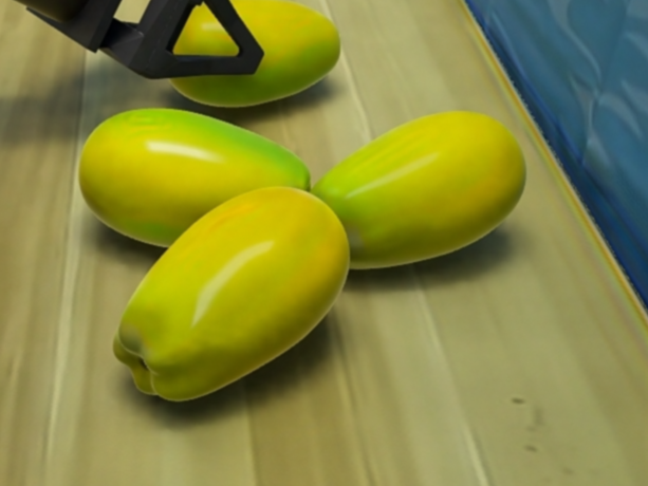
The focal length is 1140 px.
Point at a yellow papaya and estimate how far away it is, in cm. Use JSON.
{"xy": [239, 317], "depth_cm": 45.0}
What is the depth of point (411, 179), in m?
0.53
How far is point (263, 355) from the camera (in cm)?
46.5
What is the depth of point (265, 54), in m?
0.66
